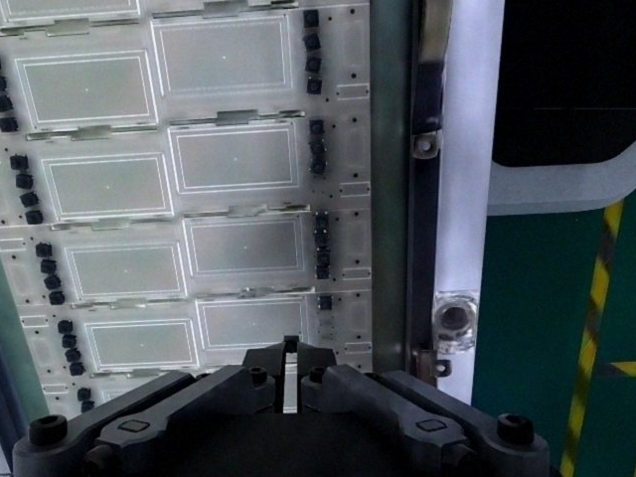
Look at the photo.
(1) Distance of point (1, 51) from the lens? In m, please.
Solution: 0.188 m
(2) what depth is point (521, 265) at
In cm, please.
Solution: 104.1 cm
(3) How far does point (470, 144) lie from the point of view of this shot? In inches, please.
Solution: 8.1 in
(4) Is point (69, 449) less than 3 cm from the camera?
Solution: no
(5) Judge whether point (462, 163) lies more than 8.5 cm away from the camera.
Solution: yes
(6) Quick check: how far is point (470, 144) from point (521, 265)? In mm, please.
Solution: 927 mm
